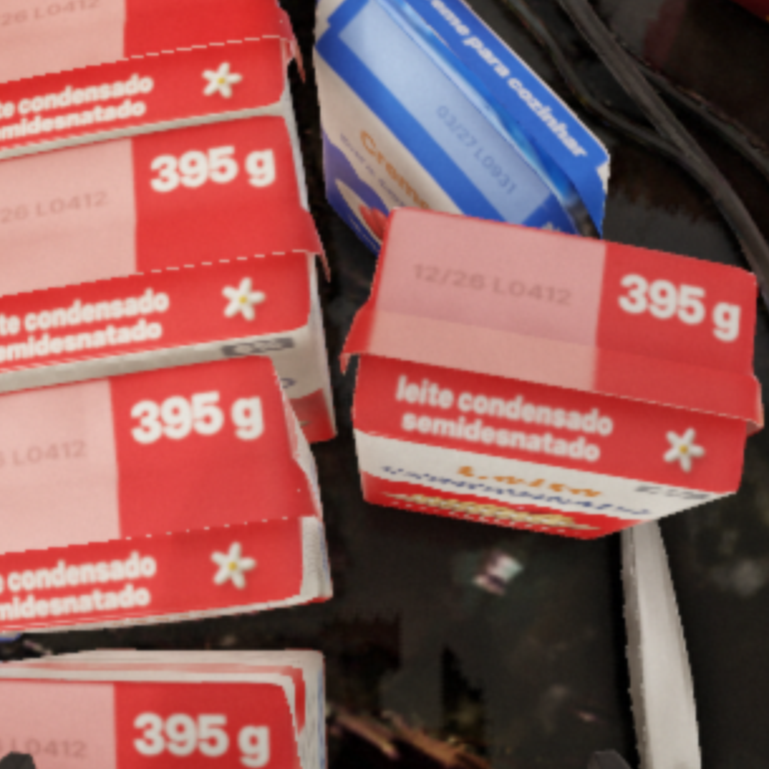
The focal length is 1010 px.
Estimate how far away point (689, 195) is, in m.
0.29
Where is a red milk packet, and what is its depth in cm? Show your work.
Location: (649, 402)
Edge pixels: (343, 347), (763, 417)
Span in pixels = sqrt((763 - 343)**2 + (417 - 347)**2) = 426 px
Real span ~ 7.0 cm
Depth = focal length * real span / span in pixels = 1010 * 7.0 / 426 = 16.6 cm
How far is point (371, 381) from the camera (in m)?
0.16
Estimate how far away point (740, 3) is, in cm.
29.7
